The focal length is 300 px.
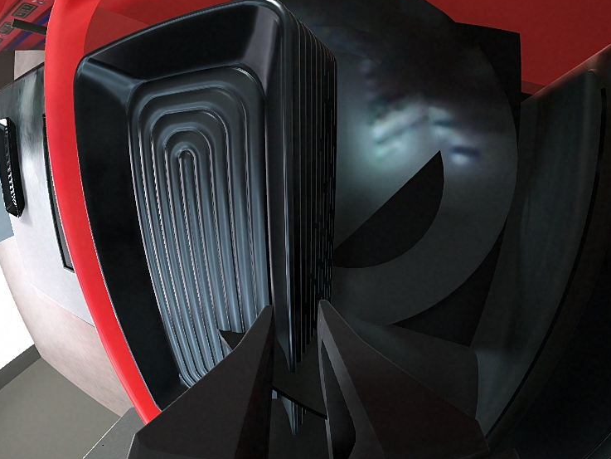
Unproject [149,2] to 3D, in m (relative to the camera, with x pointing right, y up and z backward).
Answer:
(-0.081, 0.118, -0.111)

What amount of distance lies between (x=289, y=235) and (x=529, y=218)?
96 millimetres

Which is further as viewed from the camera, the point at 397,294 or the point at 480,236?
the point at 397,294

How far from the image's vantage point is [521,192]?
121mm

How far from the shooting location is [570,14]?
0.249ft

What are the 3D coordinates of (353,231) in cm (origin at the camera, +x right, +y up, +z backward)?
(2.7, -0.1, -16.8)

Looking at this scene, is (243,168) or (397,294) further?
(397,294)

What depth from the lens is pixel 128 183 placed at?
12.1 cm

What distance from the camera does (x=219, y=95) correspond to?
0.312 feet

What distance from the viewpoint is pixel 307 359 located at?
0.367 feet

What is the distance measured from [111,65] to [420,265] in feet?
0.583

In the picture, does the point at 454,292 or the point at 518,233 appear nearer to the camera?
the point at 518,233

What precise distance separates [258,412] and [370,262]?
0.109 m

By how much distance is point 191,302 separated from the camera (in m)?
0.133

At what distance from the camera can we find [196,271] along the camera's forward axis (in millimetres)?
125

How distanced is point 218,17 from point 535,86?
217 millimetres

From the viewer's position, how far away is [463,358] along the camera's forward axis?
5.29 inches

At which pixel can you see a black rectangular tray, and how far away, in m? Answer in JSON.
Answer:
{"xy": [198, 100], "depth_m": 0.098}
